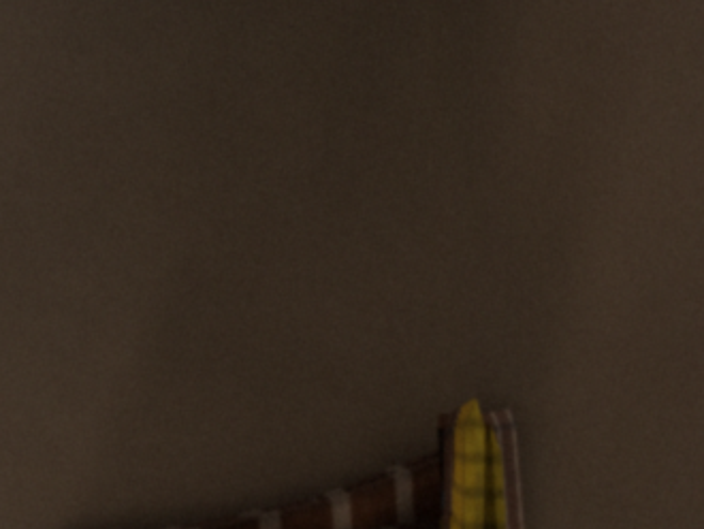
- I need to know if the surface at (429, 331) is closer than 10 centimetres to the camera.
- no
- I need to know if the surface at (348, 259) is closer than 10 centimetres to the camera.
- no
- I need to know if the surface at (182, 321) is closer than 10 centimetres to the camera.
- no
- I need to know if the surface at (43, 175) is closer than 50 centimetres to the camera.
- yes
